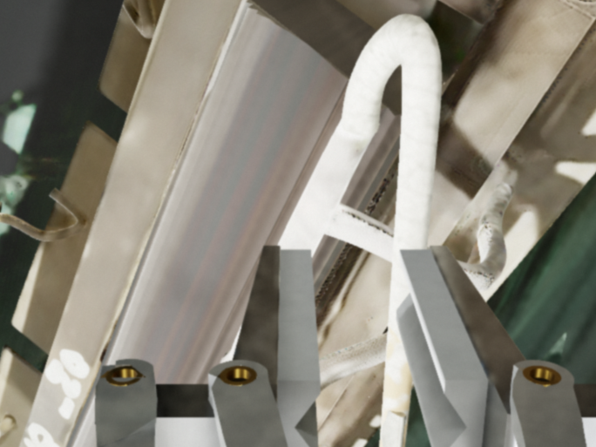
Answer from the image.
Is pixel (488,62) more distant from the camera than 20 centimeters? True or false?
true
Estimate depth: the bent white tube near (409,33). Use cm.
23.6 centimeters
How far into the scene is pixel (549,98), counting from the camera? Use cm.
36.2 centimeters
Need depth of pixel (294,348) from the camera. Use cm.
14.9 centimeters
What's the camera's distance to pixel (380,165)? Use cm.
33.5 centimeters
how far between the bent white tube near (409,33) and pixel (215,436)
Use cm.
14.9 centimeters
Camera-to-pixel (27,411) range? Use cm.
62.3 centimeters
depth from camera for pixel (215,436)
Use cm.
12.7 centimeters
